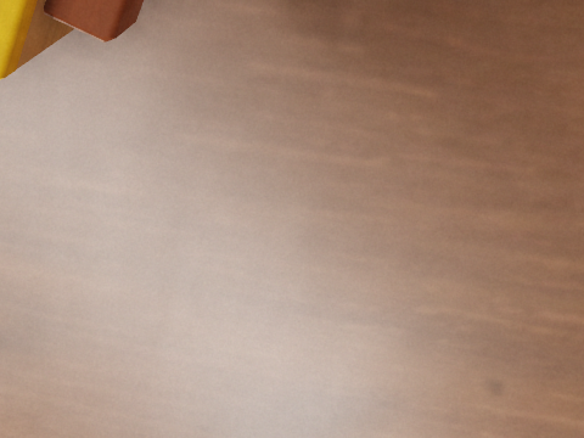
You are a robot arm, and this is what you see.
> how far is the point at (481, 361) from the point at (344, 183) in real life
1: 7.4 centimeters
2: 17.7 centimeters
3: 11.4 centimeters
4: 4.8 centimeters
4
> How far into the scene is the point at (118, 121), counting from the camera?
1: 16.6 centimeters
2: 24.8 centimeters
1
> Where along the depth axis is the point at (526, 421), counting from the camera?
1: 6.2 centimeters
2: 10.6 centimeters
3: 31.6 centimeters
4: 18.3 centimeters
4
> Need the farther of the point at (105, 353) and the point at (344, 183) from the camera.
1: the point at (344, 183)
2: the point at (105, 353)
2
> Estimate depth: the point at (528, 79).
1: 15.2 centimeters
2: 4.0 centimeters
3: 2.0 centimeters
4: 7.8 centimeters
1
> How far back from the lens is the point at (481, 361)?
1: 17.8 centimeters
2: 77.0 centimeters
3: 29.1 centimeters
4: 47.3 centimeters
1
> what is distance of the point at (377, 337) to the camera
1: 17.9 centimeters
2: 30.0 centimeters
1
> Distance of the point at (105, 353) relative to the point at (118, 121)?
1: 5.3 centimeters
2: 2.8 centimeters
1
